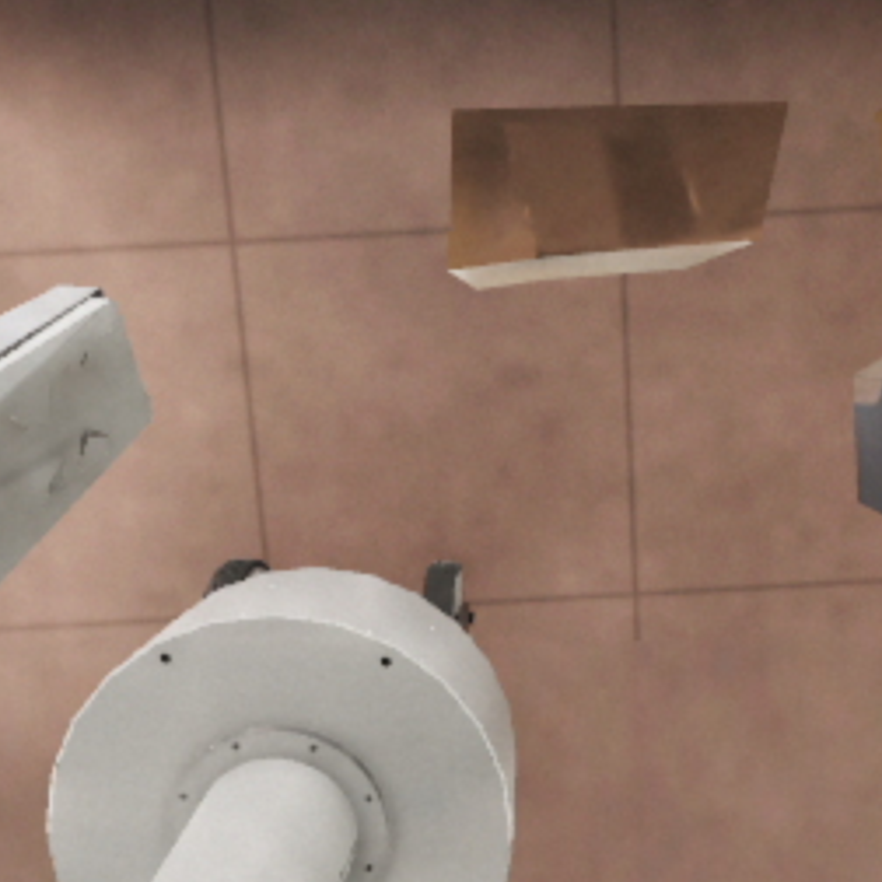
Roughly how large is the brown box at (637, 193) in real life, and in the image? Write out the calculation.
Real size ≈ 32.6 cm
Opposite edges: (452, 199), (769, 190)
Size in pixels = √((769 - 452)² + (199 - 190)²) = 317 px
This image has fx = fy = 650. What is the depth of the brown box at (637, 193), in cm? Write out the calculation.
Distance from the camera = focal length · real size / size in pixels = 650 · 32.6 / 317 = 66.8 cm
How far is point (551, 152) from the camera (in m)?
0.661
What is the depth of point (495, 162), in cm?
66.2
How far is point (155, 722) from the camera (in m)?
0.742
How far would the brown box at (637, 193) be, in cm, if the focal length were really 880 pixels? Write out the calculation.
Distance from the camera = focal length · real size / size in pixels = 880 · 32.6 / 317 = 90.5 cm
